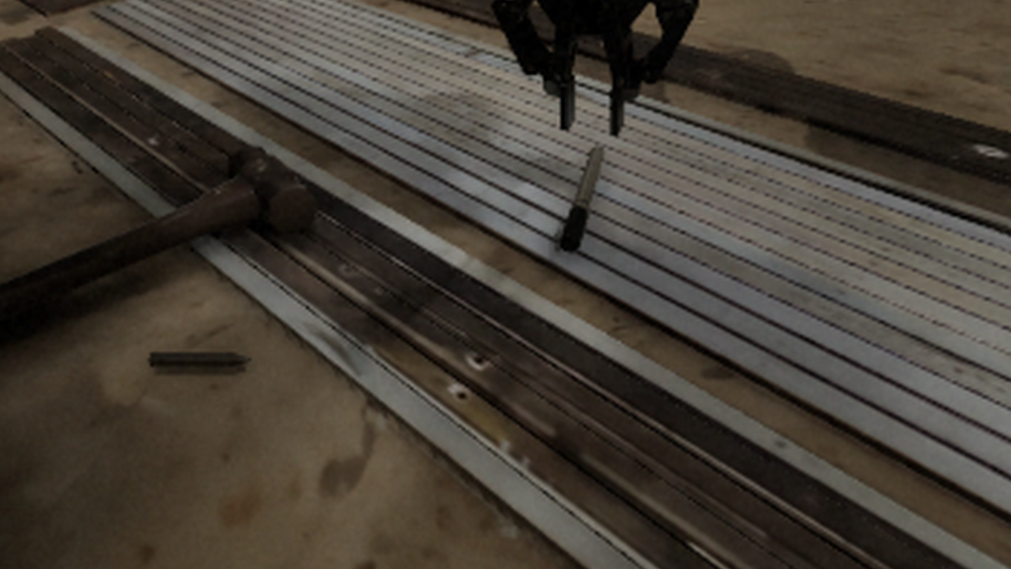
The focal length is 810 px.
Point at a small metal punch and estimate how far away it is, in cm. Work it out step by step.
Pixel: (186, 359)
Edge pixels: (147, 359), (250, 359)
Apparent span = 250 - 147 = 103 px
True span ~ 6.6 cm
Depth = focal length * true span / apparent span = 810 * 6.6 / 103 = 51.9 cm
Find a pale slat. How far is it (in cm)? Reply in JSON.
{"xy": [735, 420], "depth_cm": 43.8}
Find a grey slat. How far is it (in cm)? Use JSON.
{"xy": [914, 226], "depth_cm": 57.6}
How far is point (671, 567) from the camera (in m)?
0.37
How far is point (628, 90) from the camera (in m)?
0.56
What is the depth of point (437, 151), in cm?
70.6
